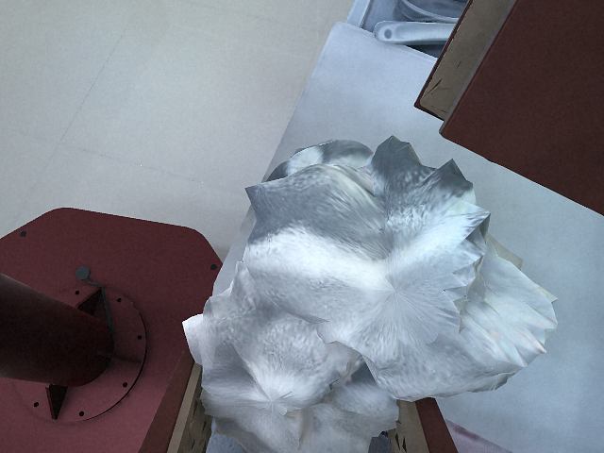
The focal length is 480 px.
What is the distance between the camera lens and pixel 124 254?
0.975 m

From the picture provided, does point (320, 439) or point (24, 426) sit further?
point (24, 426)

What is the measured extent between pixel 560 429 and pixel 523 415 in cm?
2.3

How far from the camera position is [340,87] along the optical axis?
1.185ft

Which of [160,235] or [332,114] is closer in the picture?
[332,114]

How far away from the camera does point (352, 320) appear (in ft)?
0.288

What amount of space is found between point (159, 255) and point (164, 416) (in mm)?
914

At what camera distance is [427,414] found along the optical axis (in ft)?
0.322

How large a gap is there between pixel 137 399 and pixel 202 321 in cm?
86.2

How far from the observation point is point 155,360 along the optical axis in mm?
894

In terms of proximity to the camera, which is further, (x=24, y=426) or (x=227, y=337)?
(x=24, y=426)

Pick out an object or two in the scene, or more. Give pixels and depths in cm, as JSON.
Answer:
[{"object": "crumpled white tissue", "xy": [335, 326], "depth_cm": 9.0}]

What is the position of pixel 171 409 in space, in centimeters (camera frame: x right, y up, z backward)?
(-2.7, -3.8, -10.0)

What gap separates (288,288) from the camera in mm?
93

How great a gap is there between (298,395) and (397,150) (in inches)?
2.12

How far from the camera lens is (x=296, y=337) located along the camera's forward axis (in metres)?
0.096

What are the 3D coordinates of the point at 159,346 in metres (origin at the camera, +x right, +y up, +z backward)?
(-0.272, -0.229, -0.904)

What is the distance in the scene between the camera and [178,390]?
105 mm
